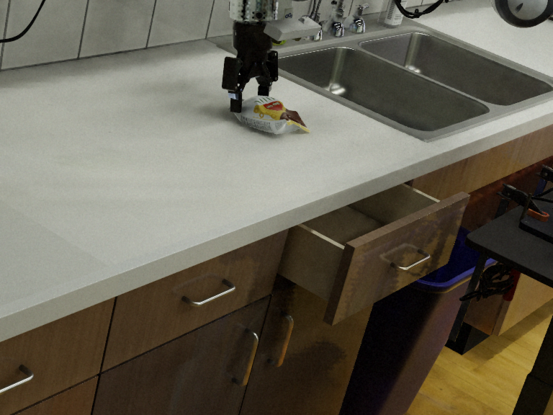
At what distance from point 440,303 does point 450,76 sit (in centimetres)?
73.2

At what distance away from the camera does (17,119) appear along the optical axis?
1.967m

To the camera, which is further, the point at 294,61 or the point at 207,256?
the point at 294,61

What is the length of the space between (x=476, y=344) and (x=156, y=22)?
1546 mm

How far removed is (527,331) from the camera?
365.5 centimetres

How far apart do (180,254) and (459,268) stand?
1.407 metres

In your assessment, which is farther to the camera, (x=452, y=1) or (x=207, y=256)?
(x=452, y=1)

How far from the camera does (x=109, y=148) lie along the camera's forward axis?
1954 millimetres

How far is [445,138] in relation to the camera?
2411mm

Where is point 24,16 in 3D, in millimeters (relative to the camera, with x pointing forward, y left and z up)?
(2139, 454, 345)

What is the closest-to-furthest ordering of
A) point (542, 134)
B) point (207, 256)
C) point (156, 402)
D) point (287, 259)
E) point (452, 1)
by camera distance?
point (207, 256) → point (156, 402) → point (287, 259) → point (542, 134) → point (452, 1)

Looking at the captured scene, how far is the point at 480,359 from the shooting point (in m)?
3.421

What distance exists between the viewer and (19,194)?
1.721m

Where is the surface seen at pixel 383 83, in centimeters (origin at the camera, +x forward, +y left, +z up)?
(284.4, -25.7, 29.8)

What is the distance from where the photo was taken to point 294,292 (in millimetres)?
2123

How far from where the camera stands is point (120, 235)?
167.9 centimetres

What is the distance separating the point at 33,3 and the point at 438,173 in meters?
0.883

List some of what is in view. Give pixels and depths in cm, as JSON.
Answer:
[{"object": "snack bag", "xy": [272, 119], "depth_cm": 215.7}]
